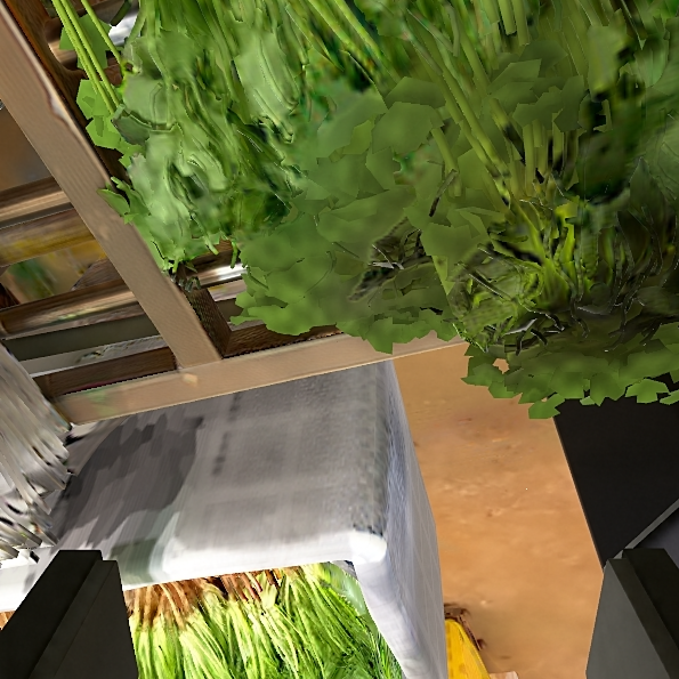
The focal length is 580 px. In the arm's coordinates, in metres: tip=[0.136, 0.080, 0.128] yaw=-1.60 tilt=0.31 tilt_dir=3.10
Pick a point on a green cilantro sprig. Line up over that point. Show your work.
Green cilantro sprig: at (89, 55)
Spot straight below the gripper: (365, 190)
Error right in the picture ≈ -0.109 m
Error up in the picture ≈ 0.039 m
Picture right, in the arm's axes = (cos(yaw), sin(yaw)) = (cos(-1.60), sin(-1.60)) = (-0.029, -1.000)
Picture up, in the arm's axes = (-sin(yaw), cos(yaw)) = (1.000, -0.029)
Move = error right * picture right + error up * picture up = -0.109 * (-0.029, -1.000) + 0.039 * (1.000, -0.029) = (0.042, 0.108) m
Target = tip + move = (0.136, 0.080) + (0.042, 0.108) = (0.178, 0.188) m
Distance to move = sqrt(0.042^2 + 0.108^2) = 0.116 m
Lined up before the move (within 0.02 m)? 0.116 >= 0.02, so no
